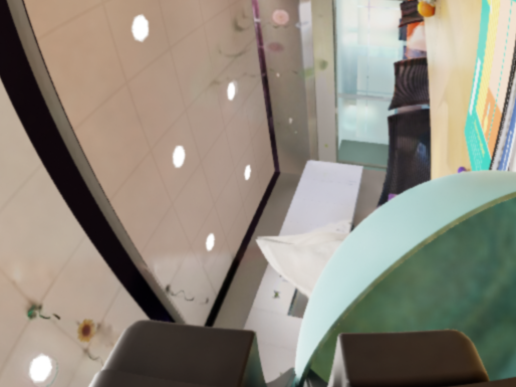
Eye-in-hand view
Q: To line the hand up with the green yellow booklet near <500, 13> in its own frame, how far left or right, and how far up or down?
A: right by 214 mm and up by 185 mm
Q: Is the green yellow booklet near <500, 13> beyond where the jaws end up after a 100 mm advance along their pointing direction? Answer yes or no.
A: yes
